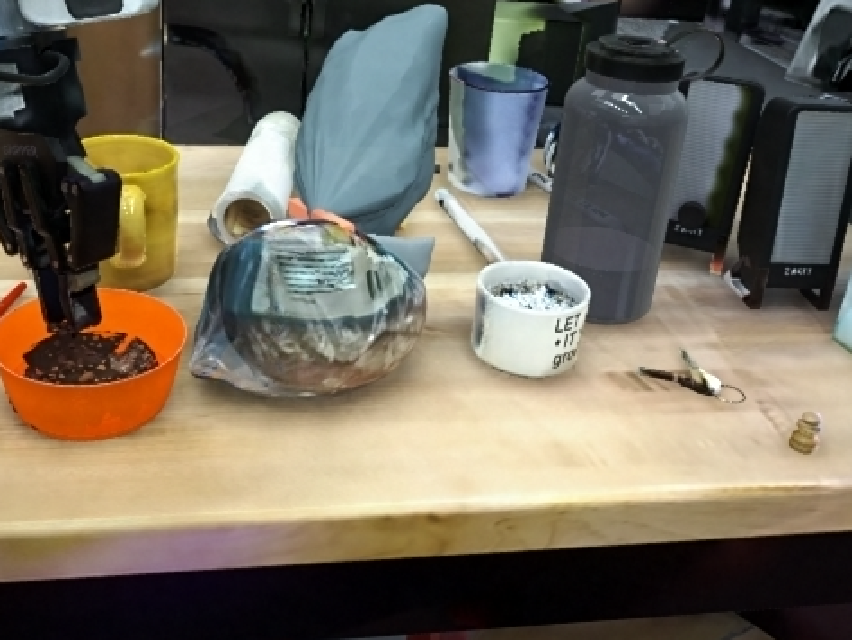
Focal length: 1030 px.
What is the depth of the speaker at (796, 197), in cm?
82.3
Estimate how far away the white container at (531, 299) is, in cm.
71.2
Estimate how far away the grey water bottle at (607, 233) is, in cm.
78.6
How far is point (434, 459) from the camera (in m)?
0.63
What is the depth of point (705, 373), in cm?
73.8
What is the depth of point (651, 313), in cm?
82.6
